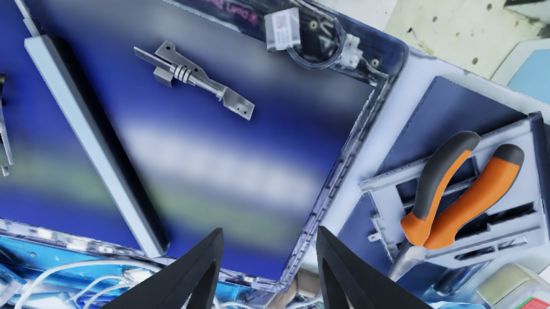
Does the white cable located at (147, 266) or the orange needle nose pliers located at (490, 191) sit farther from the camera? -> the white cable
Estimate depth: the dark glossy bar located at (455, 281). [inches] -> 8.7 inches
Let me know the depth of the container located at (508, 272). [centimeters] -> 23.1 centimeters
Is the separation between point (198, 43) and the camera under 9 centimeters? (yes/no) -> no
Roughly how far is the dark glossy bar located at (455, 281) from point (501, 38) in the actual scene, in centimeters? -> 111.4 centimeters
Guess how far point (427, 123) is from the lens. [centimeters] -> 16.8 centimeters
